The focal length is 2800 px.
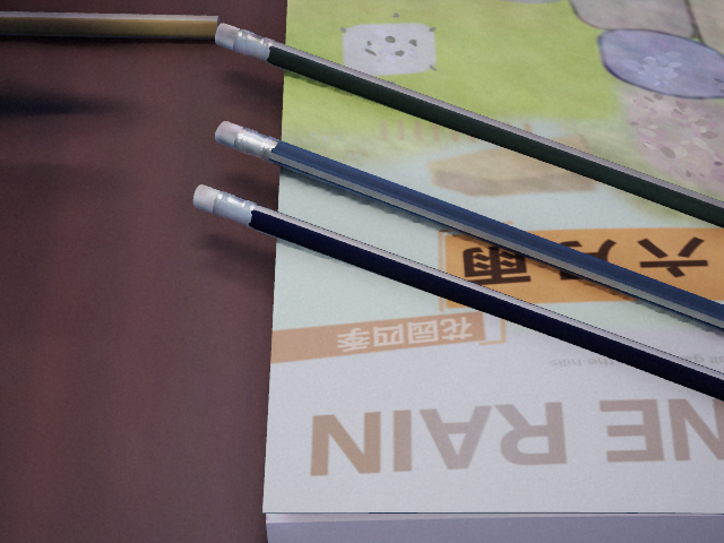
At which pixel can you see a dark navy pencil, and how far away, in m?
(713, 386), 0.720 m

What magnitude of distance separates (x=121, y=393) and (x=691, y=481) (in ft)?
0.516

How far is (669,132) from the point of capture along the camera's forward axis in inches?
31.02

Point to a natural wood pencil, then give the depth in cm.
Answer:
(186, 32), 84.5 cm

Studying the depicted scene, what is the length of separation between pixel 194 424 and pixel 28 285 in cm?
7.1

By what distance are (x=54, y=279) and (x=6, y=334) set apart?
0.023m

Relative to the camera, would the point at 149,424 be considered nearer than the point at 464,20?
Yes

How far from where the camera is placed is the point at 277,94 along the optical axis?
83.0cm

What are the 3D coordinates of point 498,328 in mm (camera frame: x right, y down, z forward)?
(36, 15, 740)

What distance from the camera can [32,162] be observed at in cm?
81.6

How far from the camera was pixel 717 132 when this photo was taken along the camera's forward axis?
2.584 ft

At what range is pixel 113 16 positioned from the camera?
84.6 centimetres

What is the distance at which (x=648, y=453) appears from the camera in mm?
709

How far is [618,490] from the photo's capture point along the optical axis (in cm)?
70.1

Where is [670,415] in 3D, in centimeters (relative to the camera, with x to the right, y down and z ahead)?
(7.9, 3.7, 71.8)

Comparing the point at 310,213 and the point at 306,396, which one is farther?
the point at 310,213

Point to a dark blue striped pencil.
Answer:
[669, 294]

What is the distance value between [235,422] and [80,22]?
0.162 metres

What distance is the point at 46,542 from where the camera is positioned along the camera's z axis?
721mm

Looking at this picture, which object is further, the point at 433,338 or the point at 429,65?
the point at 429,65
